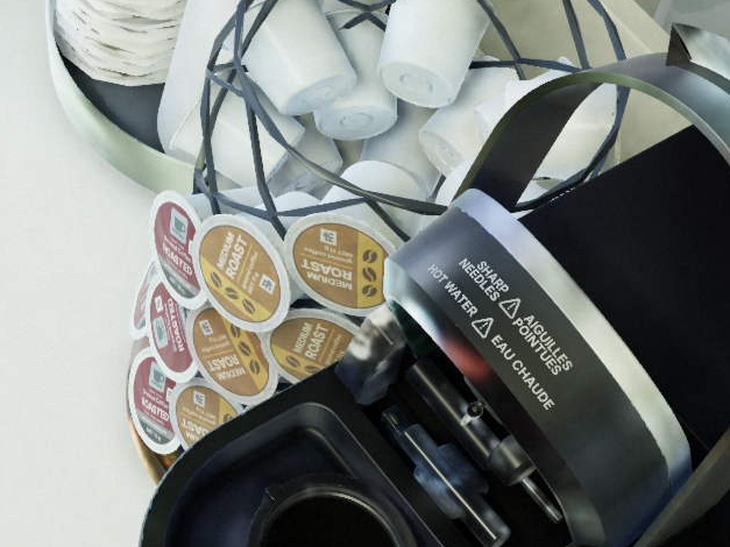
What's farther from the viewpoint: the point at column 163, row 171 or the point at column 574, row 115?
point at column 163, row 171

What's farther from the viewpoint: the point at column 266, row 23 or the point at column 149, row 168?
point at column 149, row 168

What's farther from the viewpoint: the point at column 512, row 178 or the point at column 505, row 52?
point at column 505, row 52

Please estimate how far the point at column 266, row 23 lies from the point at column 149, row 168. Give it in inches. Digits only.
8.2

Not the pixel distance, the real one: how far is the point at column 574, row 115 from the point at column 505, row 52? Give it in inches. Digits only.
13.9

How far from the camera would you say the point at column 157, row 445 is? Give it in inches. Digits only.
36.4

